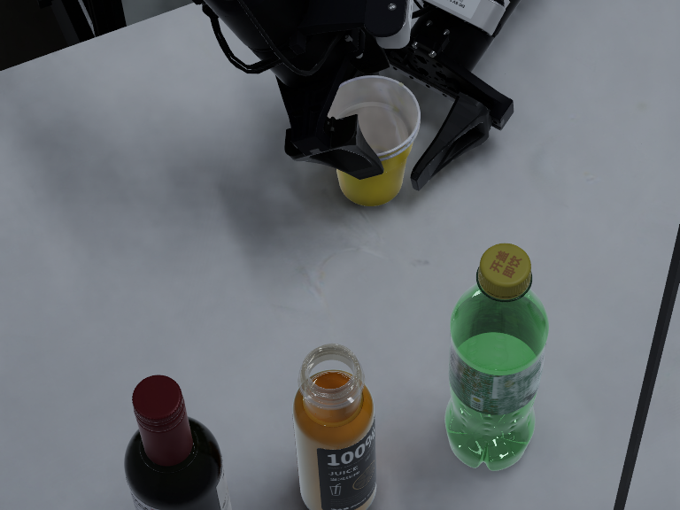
What's the camera's distance to the surface at [33, 200]? [m]
Answer: The z-distance from the camera to the surface at [33, 200] is 1.46 metres.
If I drew a straight line from the orange juice bottle at pixel [333, 446] to the green plastic soda bottle at pixel [490, 409], how long would it be? [m]
Answer: Measured in 3D, the distance from the orange juice bottle at pixel [333, 446] to the green plastic soda bottle at pixel [490, 409] is 0.11 metres.
Is the dark wine bottle at pixel [173, 463] farther from the camera than the surface at [44, 443], or is it the other way around?
Answer: Of the dark wine bottle at pixel [173, 463] and the surface at [44, 443], the more remote from the camera is the surface at [44, 443].
Compute the depth of the surface at [590, 405] in camera coordinates. [m]
Answer: The distance between the camera and the surface at [590, 405] comes out to 1.36 metres.
